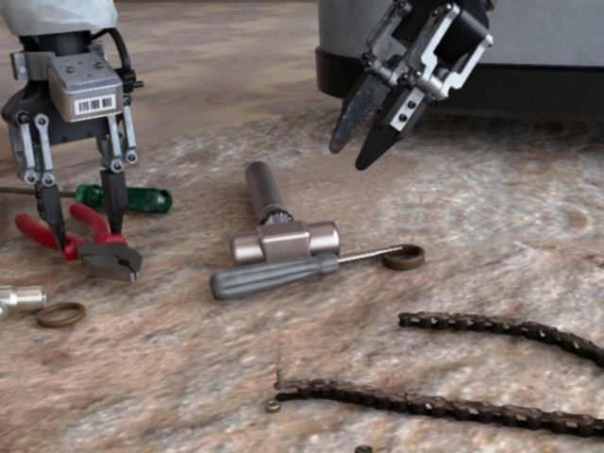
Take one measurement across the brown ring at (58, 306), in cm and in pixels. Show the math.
Actual size ≈ 3.3 cm
Edges: (36, 319), (85, 311)
Size in pixels = √((85 - 36)² + (319 - 311)²) = 50 px
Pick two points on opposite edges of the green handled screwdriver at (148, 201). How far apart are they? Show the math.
Actual size ≈ 2.4 cm
Edges: (148, 214), (150, 186)
Size in pixels = √((150 - 148)² + (214 - 186)²) = 28 px
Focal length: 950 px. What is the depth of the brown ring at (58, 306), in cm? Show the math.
Distance = focal length · actual size / size in pixels = 950 · 3.3 / 50 = 62.7 cm
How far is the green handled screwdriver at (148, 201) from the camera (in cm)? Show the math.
Distance = focal length · actual size / size in pixels = 950 · 2.4 / 28 = 81.4 cm
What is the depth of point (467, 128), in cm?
107.4
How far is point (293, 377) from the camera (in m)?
0.55
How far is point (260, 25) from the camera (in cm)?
241.8
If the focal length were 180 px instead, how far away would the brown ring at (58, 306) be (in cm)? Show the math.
Distance = focal length · actual size / size in pixels = 180 · 3.3 / 50 = 11.9 cm
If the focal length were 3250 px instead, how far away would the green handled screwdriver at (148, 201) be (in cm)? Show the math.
Distance = focal length · actual size / size in pixels = 3250 · 2.4 / 28 = 278.6 cm
